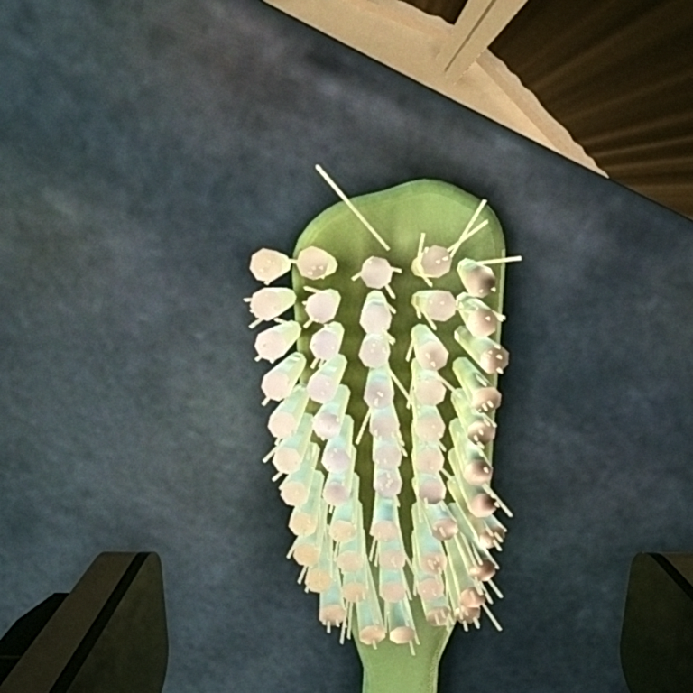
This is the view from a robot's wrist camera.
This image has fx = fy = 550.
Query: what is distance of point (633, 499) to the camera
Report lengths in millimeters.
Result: About 100 millimeters.
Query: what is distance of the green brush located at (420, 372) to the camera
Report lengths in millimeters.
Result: About 76 millimeters.
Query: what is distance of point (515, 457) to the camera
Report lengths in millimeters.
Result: About 98 millimeters.
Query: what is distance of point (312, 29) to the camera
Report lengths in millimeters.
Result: About 82 millimeters.
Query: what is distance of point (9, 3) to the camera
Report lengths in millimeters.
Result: About 80 millimeters.
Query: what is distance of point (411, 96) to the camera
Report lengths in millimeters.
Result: About 83 millimeters.
